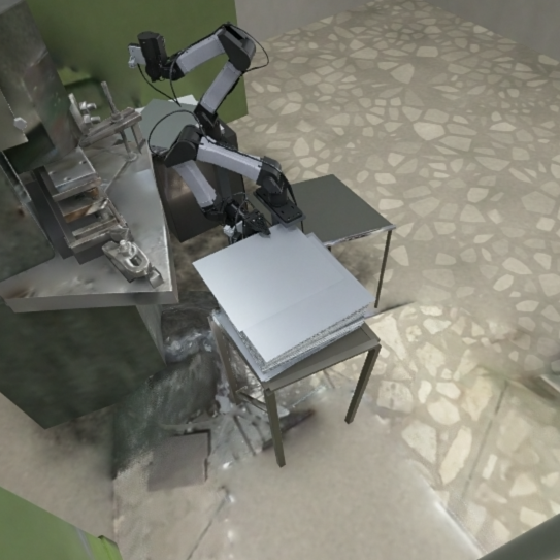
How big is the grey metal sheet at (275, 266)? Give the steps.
Real size ≈ 36.7 cm
Edge pixels: (215, 297), (315, 246)
Apparent size = √((315 − 215)² + (297 − 246)²) = 112 px
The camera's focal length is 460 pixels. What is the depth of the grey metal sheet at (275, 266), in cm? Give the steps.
Depth = focal length × real size / apparent size = 460 × 36.7 / 112 = 150.7 cm
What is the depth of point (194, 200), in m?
2.533
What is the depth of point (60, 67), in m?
2.542
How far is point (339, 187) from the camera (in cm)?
204.2
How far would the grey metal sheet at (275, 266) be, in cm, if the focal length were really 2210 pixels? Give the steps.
Depth = focal length × real size / apparent size = 2210 × 36.7 / 112 = 724.2 cm
